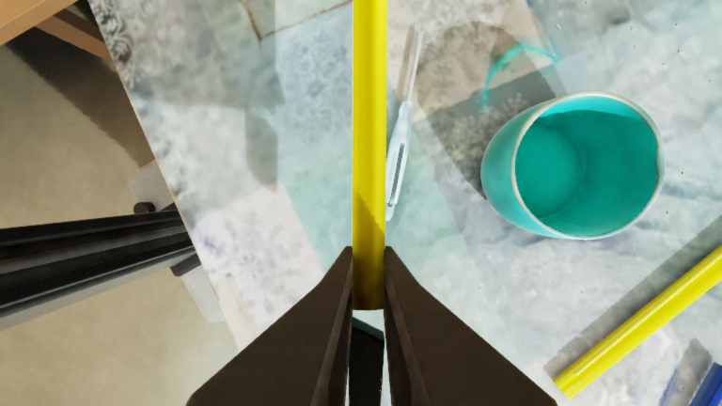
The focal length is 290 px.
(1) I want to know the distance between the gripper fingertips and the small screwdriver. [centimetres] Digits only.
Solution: 9.5
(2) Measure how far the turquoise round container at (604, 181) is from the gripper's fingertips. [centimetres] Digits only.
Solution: 15.9
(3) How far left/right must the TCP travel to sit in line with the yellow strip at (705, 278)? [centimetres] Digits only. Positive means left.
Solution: -21.1
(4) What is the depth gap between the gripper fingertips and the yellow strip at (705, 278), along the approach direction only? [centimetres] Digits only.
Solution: 4.4
